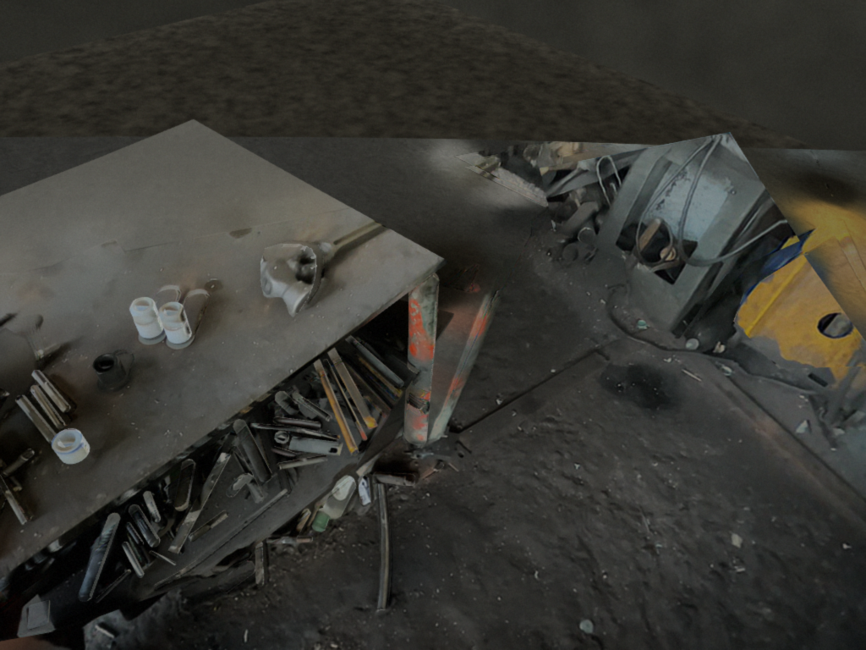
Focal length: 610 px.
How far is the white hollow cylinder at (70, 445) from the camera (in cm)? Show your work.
Actual size ~ 4.2 cm
Edge pixels: (60, 431), (81, 460)
Size in the image = sqrt((81 - 60)**2 + (460 - 431)**2) = 36 px
Depth = focal length * actual size / size in the image = 610 * 4.2 / 36 = 71.2 cm
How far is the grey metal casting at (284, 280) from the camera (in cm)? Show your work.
Actual size ~ 8.1 cm
Edge pixels: (260, 280), (314, 280)
Size in the image = 314 - 260 = 54 px
Depth = focal length * actual size / size in the image = 610 * 8.1 / 54 = 91.5 cm
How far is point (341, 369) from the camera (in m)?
1.194
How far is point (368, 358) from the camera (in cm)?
121.5
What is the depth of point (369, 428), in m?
1.104
